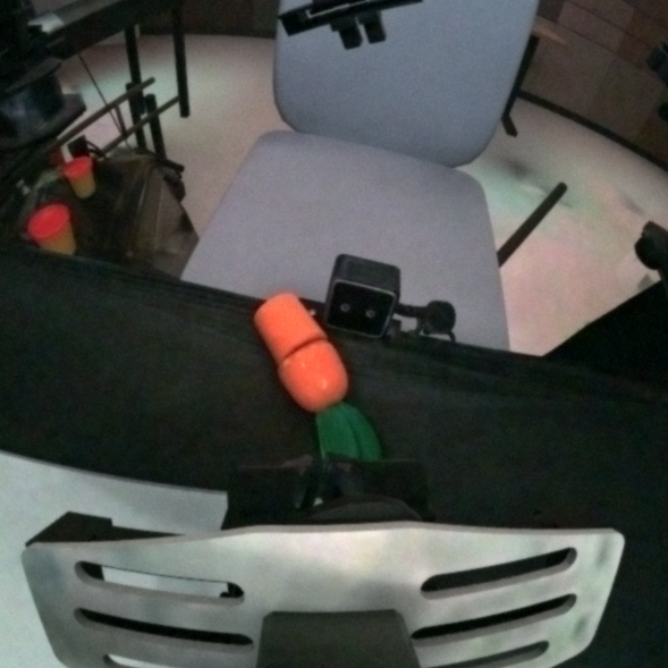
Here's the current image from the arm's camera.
1. Guess how far pixel (39, 640) is from the lens. Report lengths in centimeters.
14.2 centimetres
2. How much greater is the camera distance to the dough tub seen at (75, 168) than to pixel (612, 373)? Report lengths in centimeters.
19.2 centimetres
3. Which is nearer to us in this shot, pixel (137, 609) or the toy carrot seen at (305, 377)?
pixel (137, 609)
4. Let me know the depth of pixel (48, 268). Report lengths in centimeters.
28.9 centimetres
5. Could you check if pixel (67, 448) is closer to the camera than 9 centimetres? Write 1 for yes and 0 for no.
0
6. How far is pixel (118, 516) from me, looking through this camera? Report lengths in centimeters.
19.7 centimetres
7. I want to know how far pixel (453, 458) is from the camera. Report lengths in centimeters.
25.8 centimetres
